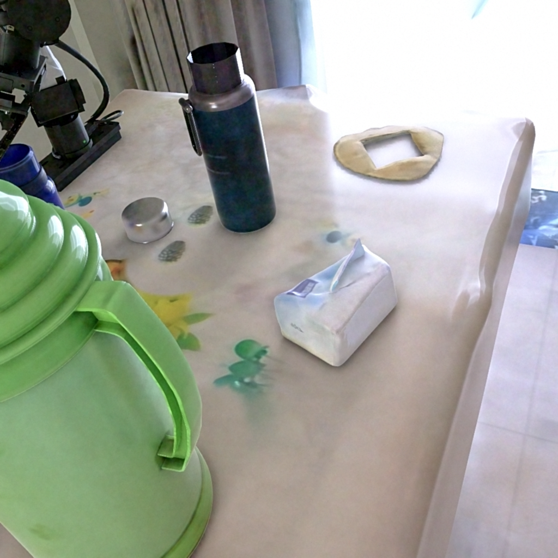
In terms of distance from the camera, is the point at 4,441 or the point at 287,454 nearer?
the point at 4,441

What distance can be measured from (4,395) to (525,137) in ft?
2.78

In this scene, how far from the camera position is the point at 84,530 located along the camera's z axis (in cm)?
42.8

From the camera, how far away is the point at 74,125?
1.01 metres

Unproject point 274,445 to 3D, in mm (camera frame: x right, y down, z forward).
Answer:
(-5, 165, 589)

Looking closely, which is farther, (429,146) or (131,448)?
(429,146)

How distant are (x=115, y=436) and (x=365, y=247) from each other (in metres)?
0.39

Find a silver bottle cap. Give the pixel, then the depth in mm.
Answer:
(135, 217), 857 mm

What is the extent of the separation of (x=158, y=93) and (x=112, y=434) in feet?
3.25

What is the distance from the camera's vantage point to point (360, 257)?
0.68 metres

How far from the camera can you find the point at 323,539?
1.688 ft

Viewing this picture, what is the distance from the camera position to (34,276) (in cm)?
32.9

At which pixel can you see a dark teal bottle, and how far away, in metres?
(224, 96), 0.716 metres

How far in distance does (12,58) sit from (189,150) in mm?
434

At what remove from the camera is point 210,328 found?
2.365 feet

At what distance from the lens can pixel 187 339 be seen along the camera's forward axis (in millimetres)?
713

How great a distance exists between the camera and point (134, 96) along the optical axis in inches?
49.09

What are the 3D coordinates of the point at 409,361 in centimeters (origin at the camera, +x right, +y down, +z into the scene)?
(14.1, 8.8, 64.1)

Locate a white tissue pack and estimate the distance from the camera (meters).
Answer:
(326, 325), 0.615 meters

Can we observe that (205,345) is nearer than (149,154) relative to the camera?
Yes
